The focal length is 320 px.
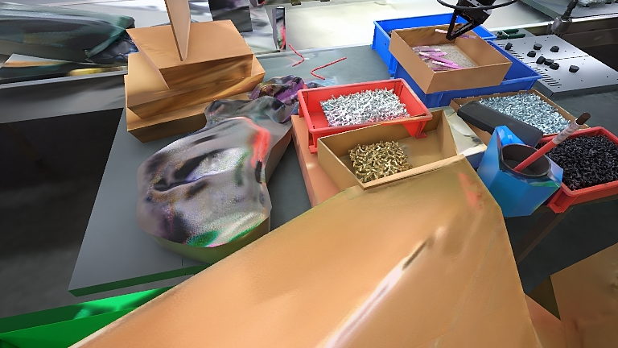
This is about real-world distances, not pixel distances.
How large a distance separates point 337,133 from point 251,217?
21.9 centimetres

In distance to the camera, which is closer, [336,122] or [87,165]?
[336,122]

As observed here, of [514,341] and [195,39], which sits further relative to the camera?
[195,39]

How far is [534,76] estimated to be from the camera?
73.5cm

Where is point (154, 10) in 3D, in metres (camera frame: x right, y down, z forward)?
(-0.605, -0.637, 1.249)

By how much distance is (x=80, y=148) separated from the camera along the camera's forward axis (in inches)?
72.02

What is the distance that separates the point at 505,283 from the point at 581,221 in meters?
1.493

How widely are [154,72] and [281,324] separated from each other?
25.66 inches

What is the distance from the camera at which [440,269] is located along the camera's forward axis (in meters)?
0.378

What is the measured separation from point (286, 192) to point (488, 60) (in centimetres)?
56.0

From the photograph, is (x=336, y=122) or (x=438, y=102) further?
(x=438, y=102)

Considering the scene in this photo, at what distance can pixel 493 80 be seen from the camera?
0.702 m

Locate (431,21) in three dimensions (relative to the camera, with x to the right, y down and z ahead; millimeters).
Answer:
(384, -477, 1001)

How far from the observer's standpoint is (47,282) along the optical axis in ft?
4.215

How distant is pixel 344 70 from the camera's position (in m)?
0.928

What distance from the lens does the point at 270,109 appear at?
0.682m

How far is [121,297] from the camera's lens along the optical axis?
18.20 inches
